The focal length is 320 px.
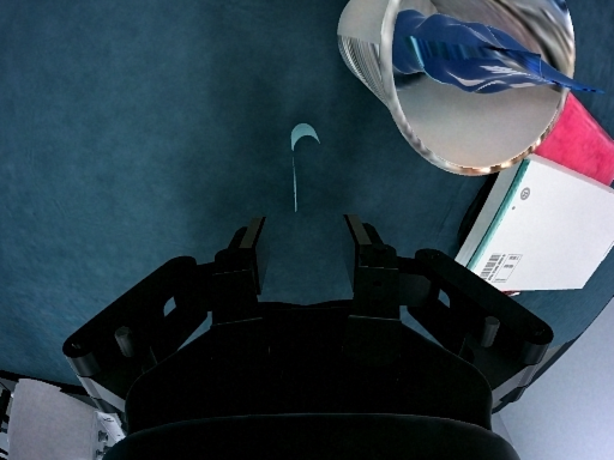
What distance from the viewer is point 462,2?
0.341ft

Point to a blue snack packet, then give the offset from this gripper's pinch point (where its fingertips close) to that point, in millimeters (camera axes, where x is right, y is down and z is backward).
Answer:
(468, 61), offset (43, -48, 86)

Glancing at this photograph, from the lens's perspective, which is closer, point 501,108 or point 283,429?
point 283,429

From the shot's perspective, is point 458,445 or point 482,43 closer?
point 458,445

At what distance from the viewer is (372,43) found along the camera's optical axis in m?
0.082

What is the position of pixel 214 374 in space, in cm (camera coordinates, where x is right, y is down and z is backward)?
(-2.0, 3.2, -6.3)

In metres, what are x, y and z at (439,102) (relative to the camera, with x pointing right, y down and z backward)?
(0.062, -0.059, -0.131)

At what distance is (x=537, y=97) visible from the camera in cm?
9.1

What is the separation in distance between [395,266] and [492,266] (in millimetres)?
153

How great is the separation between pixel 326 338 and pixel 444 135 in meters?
0.086

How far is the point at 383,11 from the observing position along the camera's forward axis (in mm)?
71

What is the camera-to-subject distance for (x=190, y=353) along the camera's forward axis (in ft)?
0.225

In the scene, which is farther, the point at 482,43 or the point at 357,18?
the point at 357,18

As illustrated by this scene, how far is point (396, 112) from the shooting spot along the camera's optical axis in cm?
7.8

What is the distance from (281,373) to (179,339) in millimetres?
55

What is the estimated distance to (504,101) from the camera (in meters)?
0.105

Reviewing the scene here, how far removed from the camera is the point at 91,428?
28.4 cm

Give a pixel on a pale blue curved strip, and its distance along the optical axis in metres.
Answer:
(296,132), 0.153 metres
